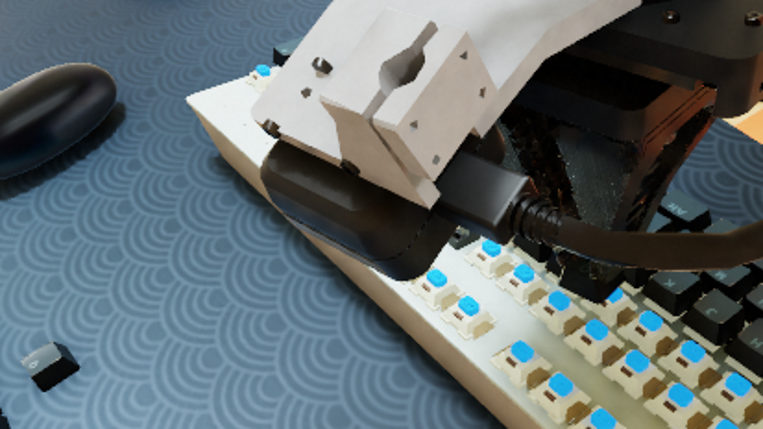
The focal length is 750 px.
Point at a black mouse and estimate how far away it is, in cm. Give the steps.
Location: (84, 100)
Edge pixels: (11, 85), (52, 156)
Size in pixels = √((52 - 11)² + (156 - 85)²) = 82 px
Actual size ≈ 4.7 cm
Distance = focal length × actual size / size in pixels = 750 × 4.7 / 82 = 43.0 cm
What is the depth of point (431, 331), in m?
0.291
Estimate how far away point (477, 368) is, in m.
0.270
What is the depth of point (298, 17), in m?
0.497
